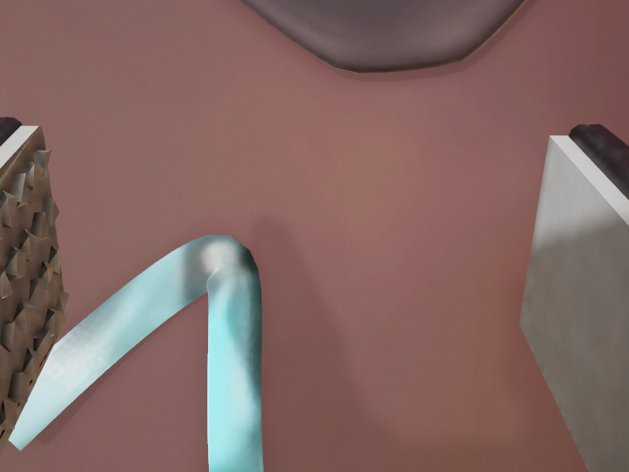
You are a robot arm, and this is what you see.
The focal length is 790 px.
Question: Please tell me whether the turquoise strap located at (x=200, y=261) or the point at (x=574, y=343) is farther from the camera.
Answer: the turquoise strap located at (x=200, y=261)

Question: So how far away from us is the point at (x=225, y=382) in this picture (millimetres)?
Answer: 162mm

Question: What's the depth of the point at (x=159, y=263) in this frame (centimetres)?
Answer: 16.6cm

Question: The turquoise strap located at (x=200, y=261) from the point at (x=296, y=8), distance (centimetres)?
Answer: 5.5cm

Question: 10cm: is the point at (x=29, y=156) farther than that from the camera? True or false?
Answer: false

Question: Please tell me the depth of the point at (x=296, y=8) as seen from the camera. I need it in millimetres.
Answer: 160mm

